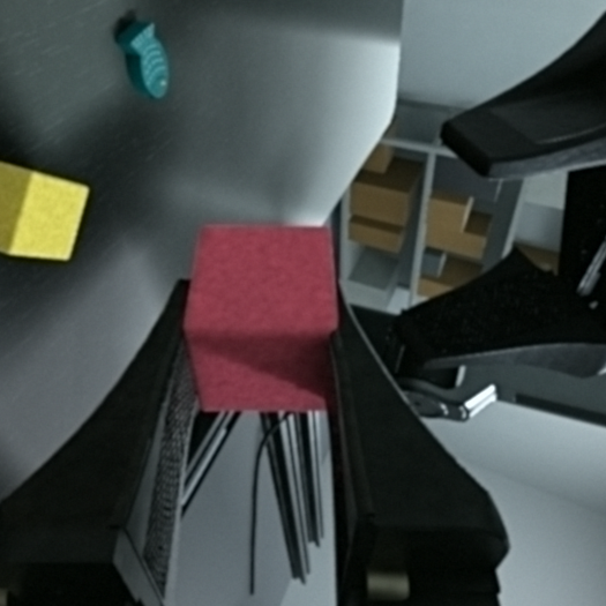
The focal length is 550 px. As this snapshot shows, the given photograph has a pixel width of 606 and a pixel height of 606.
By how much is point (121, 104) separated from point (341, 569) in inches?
10.32

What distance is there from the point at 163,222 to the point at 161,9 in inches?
5.25

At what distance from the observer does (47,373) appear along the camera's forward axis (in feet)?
1.001

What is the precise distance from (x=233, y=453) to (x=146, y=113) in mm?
406

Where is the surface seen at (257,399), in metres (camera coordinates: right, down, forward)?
(-0.012, 0.024, 0.143)

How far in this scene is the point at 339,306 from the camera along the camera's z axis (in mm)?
128

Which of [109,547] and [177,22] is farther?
[177,22]

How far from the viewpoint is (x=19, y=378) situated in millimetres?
286

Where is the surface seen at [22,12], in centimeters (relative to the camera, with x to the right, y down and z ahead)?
(-12.1, -12.5, 21.5)

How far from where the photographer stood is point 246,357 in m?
0.129

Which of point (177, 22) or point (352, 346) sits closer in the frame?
point (352, 346)

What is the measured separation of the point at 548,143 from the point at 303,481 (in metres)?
0.900

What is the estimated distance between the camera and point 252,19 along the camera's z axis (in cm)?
38.4

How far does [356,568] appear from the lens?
0.095m

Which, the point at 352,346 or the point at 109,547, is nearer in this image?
the point at 109,547

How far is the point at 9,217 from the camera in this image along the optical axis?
0.210 metres

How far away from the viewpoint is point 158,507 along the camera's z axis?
0.344 feet
